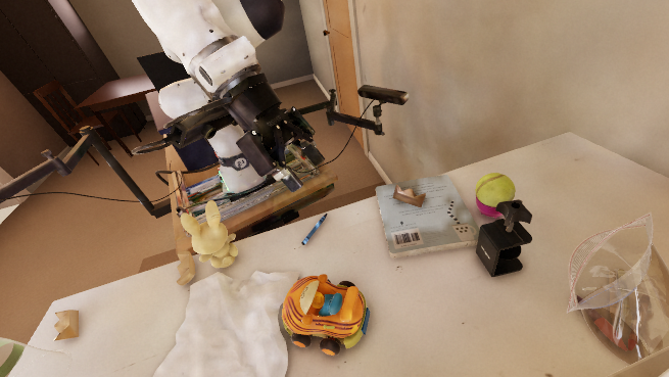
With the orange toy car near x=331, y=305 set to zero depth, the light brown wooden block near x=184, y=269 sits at 151 millimeters.
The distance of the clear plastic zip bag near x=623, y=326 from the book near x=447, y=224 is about 243 millimeters.
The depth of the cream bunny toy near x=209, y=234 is 491 millimeters.
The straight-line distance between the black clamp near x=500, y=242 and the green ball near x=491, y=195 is 108 millimeters.
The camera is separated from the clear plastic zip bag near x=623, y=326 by 306 millimeters.
